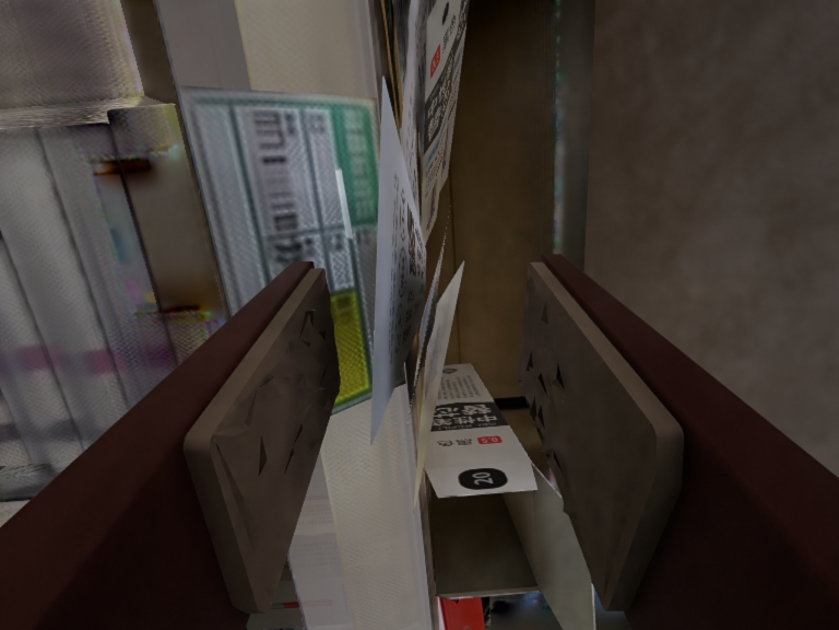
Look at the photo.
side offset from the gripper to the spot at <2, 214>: left by 18.1 centimetres
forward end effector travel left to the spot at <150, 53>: 17.7 centimetres
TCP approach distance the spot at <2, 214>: 11.2 centimetres
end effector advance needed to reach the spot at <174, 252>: 11.2 centimetres
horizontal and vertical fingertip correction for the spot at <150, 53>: left by 13.8 centimetres, up by 6.2 centimetres
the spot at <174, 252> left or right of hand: left
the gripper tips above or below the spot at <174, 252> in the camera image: below
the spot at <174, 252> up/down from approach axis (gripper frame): down by 2.2 centimetres
